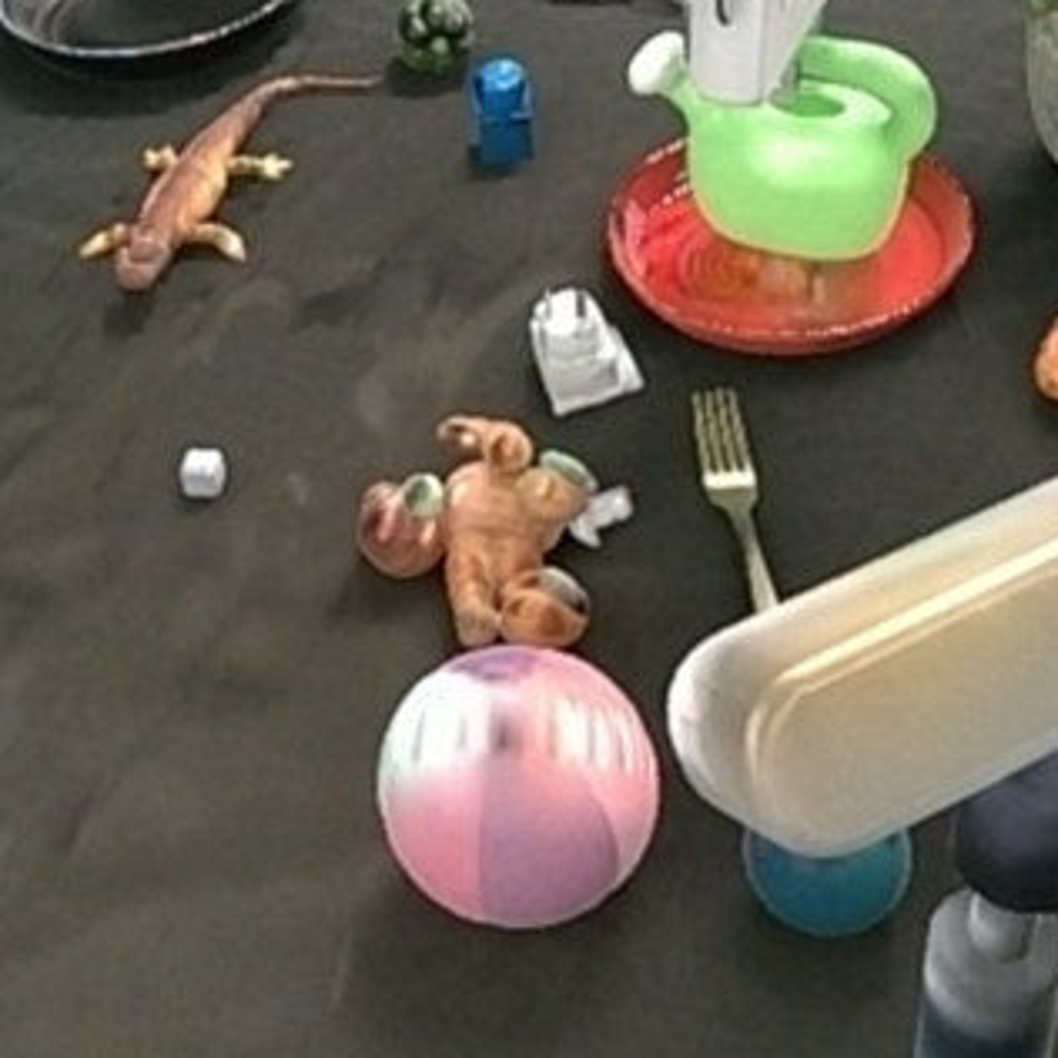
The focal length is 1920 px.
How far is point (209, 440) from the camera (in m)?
1.024
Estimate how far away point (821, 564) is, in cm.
90.2
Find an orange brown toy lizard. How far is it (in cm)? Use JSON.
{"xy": [195, 189], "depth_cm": 116.1}
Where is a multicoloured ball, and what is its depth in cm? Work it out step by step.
Pixel: (557, 798)
Edge pixels: (517, 646), (517, 926)
Size in pixels = 926 − 646 = 280 px
Physical size ≈ 10.6 cm
Depth = focal length × physical size / size in pixels = 1920 × 10.6 / 280 = 72.7 cm
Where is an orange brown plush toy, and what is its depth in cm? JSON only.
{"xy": [406, 530], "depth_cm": 90.1}
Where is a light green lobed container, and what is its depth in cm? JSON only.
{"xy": [828, 182], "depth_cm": 99.3}
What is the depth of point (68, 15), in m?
1.389
